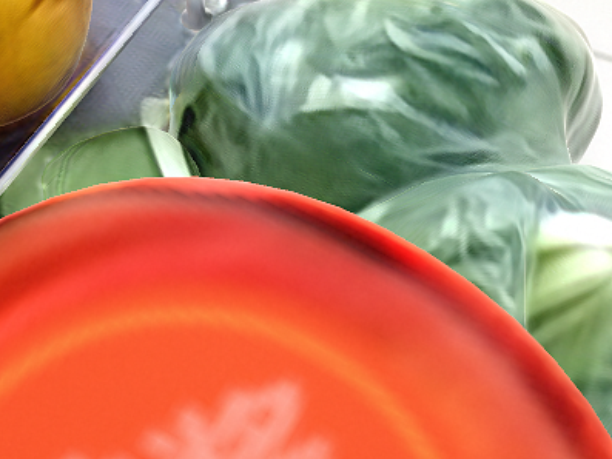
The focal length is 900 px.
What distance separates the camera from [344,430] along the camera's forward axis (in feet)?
0.283

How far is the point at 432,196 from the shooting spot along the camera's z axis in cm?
32.9

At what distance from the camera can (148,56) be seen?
41.5 cm

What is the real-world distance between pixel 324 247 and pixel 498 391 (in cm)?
2.3

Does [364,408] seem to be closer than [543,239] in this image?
Yes

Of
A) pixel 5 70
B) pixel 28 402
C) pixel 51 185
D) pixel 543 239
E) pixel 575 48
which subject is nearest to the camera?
pixel 28 402

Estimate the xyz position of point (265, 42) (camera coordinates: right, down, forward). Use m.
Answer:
(-0.018, -0.083, 0.395)

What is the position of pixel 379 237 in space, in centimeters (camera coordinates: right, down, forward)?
(0.8, 0.1, 9.9)

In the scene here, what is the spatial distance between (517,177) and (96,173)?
0.167 metres

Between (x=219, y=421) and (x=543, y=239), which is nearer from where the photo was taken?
(x=219, y=421)

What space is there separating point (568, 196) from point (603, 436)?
0.851 ft

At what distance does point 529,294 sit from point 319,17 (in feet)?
0.522

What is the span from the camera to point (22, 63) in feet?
1.133

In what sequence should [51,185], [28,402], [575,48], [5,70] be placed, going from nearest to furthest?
[28,402], [5,70], [51,185], [575,48]

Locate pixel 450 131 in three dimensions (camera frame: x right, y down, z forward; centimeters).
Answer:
(6.0, -4.1, 37.9)

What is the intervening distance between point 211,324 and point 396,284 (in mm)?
20

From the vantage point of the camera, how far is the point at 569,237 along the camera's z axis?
0.324 m

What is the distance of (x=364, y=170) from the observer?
36.7cm

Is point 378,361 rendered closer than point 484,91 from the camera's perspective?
Yes

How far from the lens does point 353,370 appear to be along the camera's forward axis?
90 millimetres

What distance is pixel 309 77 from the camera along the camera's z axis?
380mm

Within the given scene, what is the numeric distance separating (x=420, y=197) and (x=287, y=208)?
0.796ft

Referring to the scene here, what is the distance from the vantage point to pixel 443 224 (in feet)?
1.004
